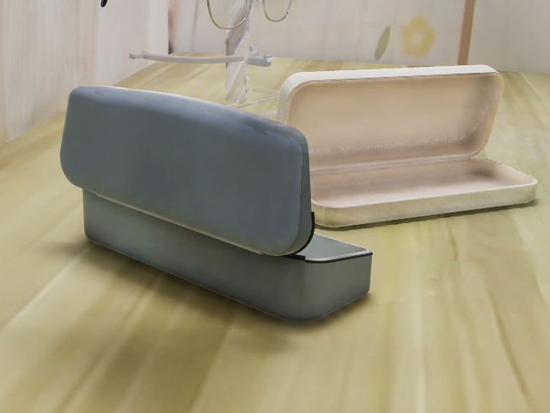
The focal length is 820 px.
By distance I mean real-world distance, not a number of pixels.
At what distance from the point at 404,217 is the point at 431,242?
0.120 feet

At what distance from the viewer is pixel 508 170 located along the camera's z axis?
0.556 m

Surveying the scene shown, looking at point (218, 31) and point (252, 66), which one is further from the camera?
point (218, 31)

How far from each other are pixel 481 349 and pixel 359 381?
61 mm

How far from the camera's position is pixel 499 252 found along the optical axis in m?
0.448

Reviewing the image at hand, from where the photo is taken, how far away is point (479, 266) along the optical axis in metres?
0.428

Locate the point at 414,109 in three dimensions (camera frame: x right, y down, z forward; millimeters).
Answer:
(95, -66, 556)

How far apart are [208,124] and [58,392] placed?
0.127 meters

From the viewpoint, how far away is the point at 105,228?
1.400 ft

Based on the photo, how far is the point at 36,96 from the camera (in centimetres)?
69.8

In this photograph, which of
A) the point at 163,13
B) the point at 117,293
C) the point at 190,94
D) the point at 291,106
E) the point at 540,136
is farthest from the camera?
the point at 163,13

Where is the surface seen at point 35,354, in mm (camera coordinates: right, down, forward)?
(-95, 59, 328)

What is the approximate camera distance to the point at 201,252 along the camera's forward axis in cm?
38.3

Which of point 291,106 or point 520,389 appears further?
point 291,106

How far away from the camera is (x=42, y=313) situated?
36.2cm

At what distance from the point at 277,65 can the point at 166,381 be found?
2.403 ft

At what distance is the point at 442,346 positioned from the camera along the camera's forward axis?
1.130 feet
